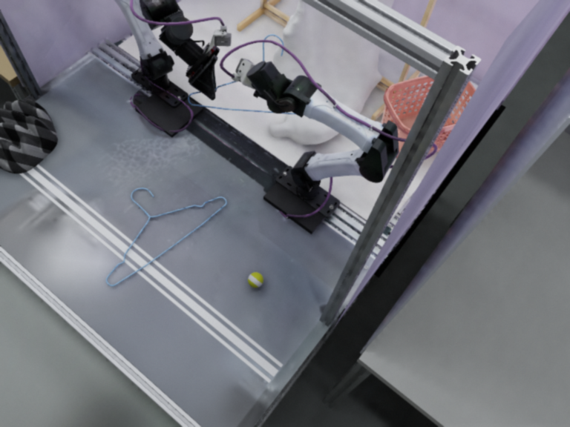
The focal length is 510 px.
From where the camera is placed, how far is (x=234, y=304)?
1380 millimetres

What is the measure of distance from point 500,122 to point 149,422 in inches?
91.83

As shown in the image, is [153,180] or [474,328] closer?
[474,328]

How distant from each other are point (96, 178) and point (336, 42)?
847 millimetres

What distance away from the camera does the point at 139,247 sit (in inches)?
56.45

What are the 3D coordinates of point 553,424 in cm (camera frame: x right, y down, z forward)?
(67.9, 53.4, 130.1)

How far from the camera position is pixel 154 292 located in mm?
1378

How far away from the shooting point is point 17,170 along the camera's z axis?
4.917 feet

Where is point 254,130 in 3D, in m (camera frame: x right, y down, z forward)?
(-0.100, -0.270, 1.662)

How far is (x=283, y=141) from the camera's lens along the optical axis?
165.0 cm

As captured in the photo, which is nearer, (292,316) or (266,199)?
(292,316)

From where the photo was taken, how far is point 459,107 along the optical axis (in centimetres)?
166.1

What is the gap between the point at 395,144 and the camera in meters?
1.220

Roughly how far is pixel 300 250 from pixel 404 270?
97.6 centimetres

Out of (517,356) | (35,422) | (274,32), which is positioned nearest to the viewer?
(35,422)

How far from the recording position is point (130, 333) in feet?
4.342

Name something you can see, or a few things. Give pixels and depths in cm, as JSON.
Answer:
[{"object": "wooden clothes rack", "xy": [269, 4], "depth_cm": 187.5}]

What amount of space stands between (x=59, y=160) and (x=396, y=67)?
1178 mm
